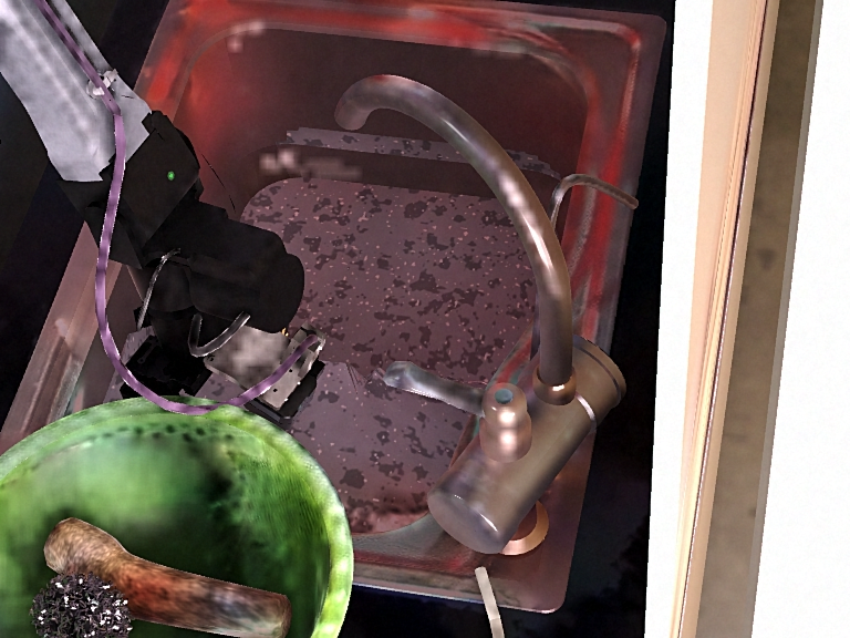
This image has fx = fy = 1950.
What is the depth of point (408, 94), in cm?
120.0
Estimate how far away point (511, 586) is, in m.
1.328
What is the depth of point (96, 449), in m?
1.331
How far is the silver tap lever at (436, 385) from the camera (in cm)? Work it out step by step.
Actual size ≈ 6.5 cm
Opposite edges: (386, 368), (482, 401)
Size in the image = √((482 - 386)² + (401 - 368)²) = 102 px
Depth = focal length × actual size / size in the image = 1950 × 6.5 / 102 = 124.3 cm
